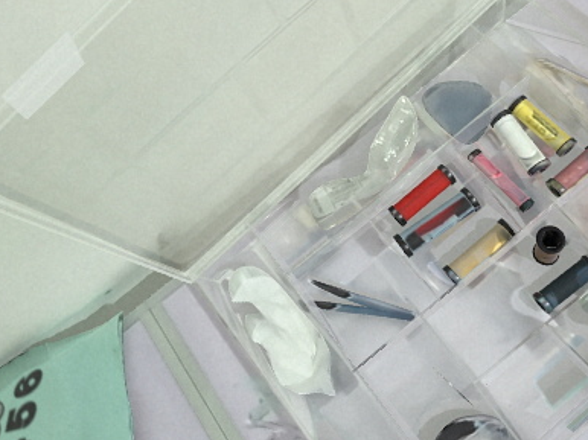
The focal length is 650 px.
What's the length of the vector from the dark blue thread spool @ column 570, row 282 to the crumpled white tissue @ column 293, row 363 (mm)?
204 mm
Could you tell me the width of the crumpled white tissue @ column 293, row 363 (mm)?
40 mm
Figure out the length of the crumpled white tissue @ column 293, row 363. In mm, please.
111 mm
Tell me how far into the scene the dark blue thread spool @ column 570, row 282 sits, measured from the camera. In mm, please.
459 mm
